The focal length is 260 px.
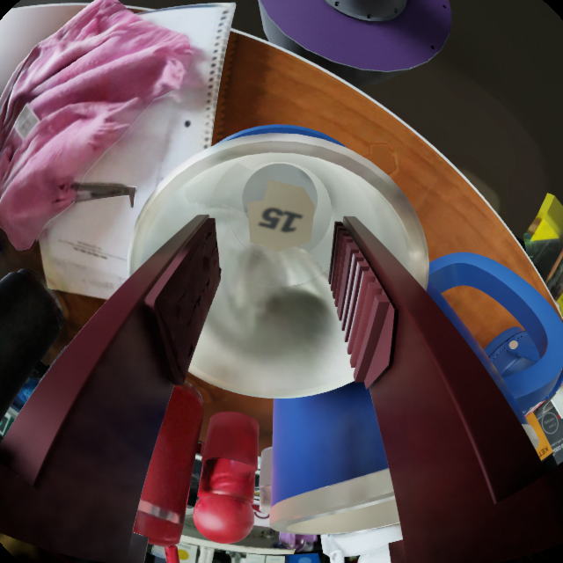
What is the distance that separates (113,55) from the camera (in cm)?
12.4

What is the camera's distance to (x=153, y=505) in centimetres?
17.9

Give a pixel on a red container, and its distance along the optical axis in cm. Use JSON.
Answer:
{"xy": [213, 508], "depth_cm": 20.6}

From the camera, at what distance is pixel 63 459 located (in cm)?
1.6

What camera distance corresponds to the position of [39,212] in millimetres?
177

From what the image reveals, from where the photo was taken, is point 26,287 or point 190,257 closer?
point 190,257

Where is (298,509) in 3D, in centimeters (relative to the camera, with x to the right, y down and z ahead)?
(0.5, 7.2, 6.2)

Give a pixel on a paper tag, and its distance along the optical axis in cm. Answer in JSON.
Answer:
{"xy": [267, 218], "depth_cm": 11.1}

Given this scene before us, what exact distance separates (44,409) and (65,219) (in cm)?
29.3

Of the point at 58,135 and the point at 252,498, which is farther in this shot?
the point at 252,498

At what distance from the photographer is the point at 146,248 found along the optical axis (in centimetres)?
5.1

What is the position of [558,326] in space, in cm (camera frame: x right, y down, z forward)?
(14.3, 2.3, 8.1)

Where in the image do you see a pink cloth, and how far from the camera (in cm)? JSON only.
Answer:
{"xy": [52, 91], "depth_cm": 12.5}

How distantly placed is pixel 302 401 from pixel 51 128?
29.6 centimetres

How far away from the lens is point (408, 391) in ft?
0.10

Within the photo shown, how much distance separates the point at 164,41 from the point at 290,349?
0.23 meters

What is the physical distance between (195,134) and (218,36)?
8.6cm

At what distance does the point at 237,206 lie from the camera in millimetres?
131

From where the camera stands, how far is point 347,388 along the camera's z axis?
3.39 inches

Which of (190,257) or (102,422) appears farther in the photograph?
(190,257)
